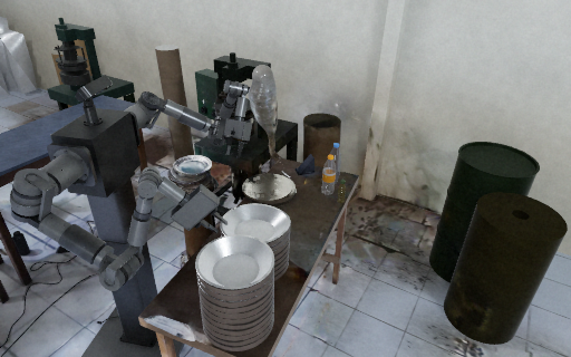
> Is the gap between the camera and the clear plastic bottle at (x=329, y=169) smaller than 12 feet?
yes
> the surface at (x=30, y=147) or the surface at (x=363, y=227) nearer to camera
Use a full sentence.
Comparing how far the surface at (x=30, y=147) and the surface at (x=363, y=227) are from the camera, the nearer is the surface at (x=30, y=147).
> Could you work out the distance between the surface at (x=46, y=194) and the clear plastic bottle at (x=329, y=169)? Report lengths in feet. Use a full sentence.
Taking depth into account, the surface at (x=46, y=194) and the clear plastic bottle at (x=329, y=169) are 3.9 feet apart.
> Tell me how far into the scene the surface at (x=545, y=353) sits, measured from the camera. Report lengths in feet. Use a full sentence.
Looking through the camera, the surface at (x=545, y=353) is about 7.2 feet away.
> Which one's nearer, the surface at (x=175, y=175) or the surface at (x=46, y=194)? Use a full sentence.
Of the surface at (x=175, y=175) and the surface at (x=46, y=194), the one in front from the camera's view is the surface at (x=46, y=194).
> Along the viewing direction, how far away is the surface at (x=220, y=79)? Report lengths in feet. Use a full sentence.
Relative to the camera, the surface at (x=220, y=79) sits at a depth of 8.4 feet.
